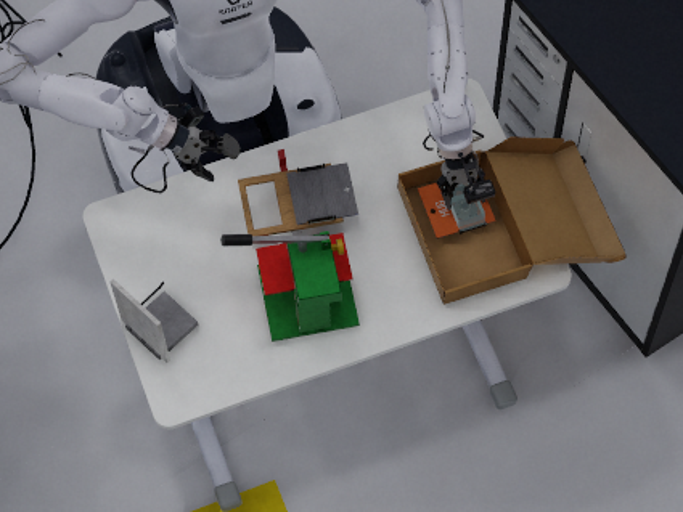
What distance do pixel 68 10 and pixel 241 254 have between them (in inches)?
27.21

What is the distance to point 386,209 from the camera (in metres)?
4.228

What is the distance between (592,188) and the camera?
427.8 cm

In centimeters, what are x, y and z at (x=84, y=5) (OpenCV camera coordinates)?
(-54.9, -53.6, 389.7)

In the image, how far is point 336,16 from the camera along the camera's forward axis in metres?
5.272

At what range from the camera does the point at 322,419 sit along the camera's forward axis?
15.479ft

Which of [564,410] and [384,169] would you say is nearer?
[384,169]

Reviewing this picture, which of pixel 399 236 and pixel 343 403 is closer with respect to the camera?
pixel 399 236

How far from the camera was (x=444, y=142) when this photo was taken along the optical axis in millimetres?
4044

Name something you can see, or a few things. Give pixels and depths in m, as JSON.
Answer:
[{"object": "grey stand", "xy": [159, 337], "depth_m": 3.933}, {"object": "flat rectangular panel", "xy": [309, 199], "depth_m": 4.150}, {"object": "green press", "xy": [293, 294], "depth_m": 4.121}, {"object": "cabinet drawer", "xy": [542, 77], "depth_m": 4.371}]

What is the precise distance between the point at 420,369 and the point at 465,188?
34.38 inches

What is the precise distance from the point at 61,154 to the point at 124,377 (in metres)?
0.709

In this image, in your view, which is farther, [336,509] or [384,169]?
[336,509]

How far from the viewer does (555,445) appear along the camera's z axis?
4.666 meters

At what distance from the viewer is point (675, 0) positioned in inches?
166.94

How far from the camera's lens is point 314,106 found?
470.0cm

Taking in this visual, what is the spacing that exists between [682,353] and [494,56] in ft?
3.392

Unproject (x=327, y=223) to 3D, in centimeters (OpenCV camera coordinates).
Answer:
(-3.3, -7.3, 413.2)
